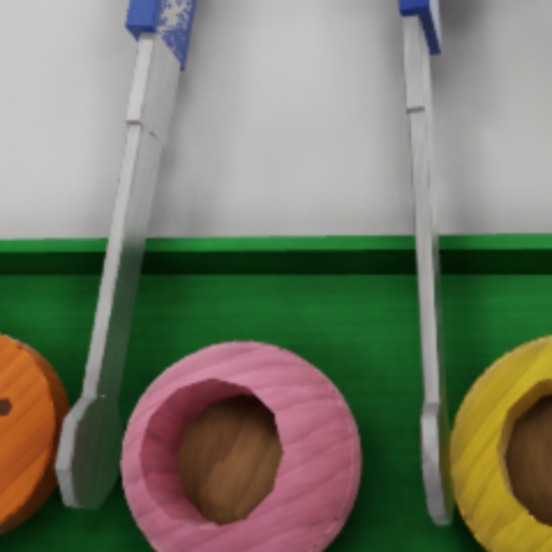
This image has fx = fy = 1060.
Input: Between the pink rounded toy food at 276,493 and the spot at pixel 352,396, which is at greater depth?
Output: the spot at pixel 352,396
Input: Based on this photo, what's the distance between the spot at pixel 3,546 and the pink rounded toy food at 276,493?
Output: approximately 6.2 cm
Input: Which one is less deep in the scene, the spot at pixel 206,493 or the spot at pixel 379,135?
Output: the spot at pixel 206,493
